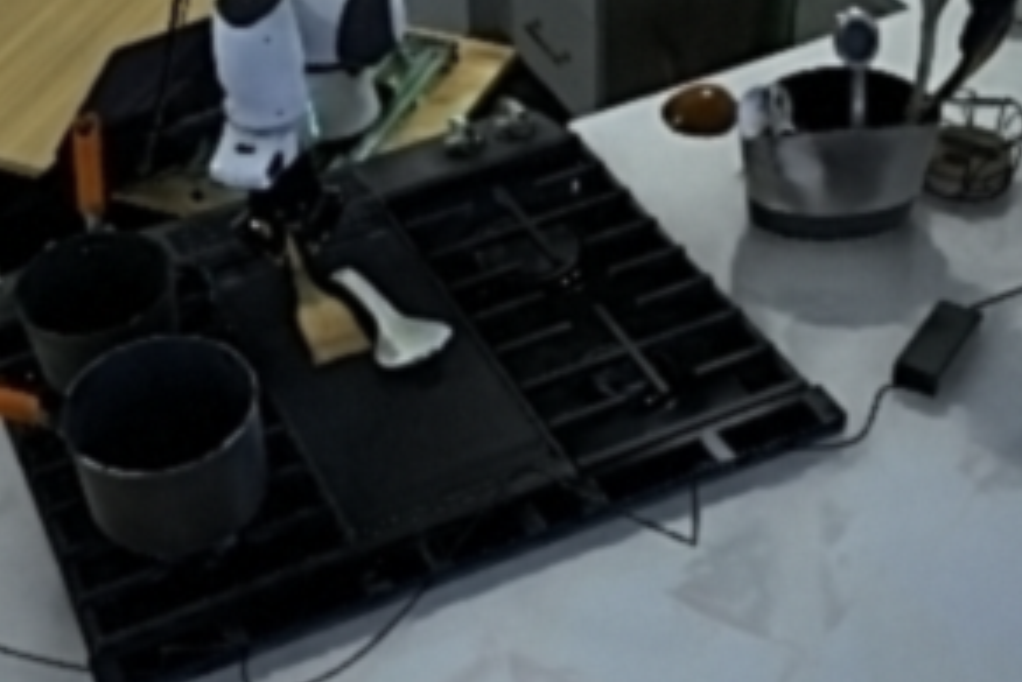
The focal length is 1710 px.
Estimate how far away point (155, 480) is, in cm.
155.2
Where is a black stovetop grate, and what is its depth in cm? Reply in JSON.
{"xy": [652, 260], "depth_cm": 187.7}
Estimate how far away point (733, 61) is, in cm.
277.2
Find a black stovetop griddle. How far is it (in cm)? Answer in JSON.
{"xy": [414, 442], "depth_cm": 172.0}
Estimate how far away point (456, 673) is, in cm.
154.3
